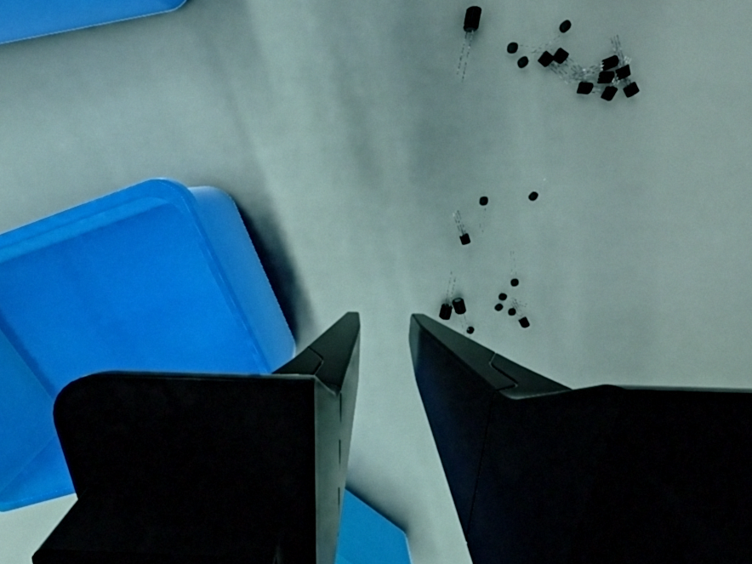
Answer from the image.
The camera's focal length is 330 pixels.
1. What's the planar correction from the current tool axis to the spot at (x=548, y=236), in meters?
right by 0.096 metres; up by 0.014 metres
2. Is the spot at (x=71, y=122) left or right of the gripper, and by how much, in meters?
left by 0.148 metres
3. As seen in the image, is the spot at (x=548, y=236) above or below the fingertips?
above
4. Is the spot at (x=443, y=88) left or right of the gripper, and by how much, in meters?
right by 0.032 metres
